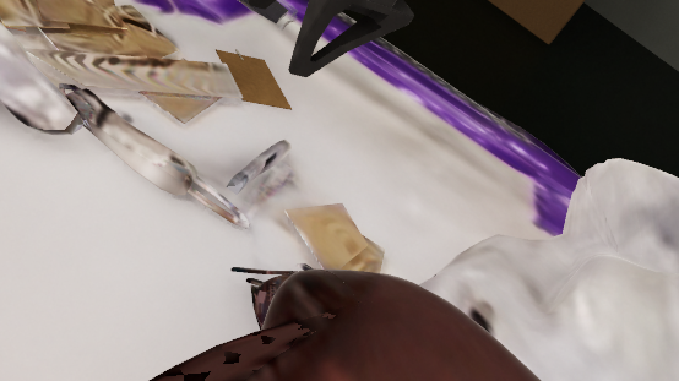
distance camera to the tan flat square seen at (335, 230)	69.2 centimetres
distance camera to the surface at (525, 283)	71.4 centimetres
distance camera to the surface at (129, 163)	63.5 centimetres
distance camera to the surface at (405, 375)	48.8 centimetres
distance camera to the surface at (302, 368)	46.7 centimetres
